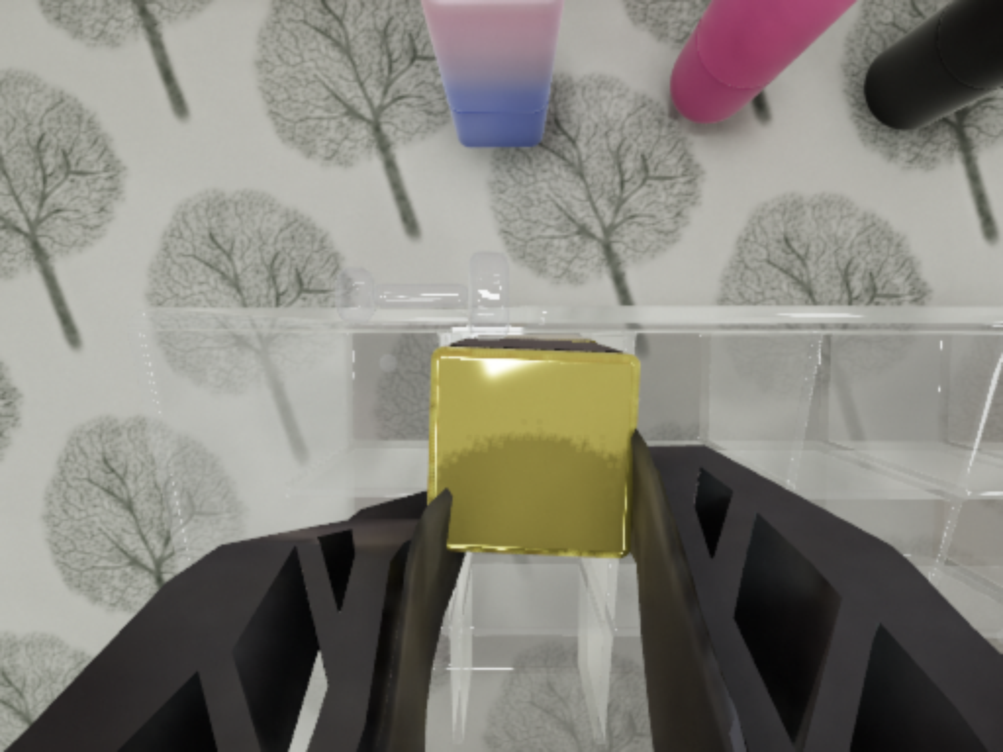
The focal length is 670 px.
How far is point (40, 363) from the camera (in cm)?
16.6
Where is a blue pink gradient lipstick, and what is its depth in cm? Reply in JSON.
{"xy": [527, 136], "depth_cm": 15.1}
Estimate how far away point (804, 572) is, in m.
0.057
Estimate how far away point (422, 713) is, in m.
0.062
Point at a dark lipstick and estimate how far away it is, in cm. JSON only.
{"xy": [917, 91], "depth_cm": 14.2}
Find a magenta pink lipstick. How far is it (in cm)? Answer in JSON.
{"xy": [696, 89], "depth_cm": 13.9}
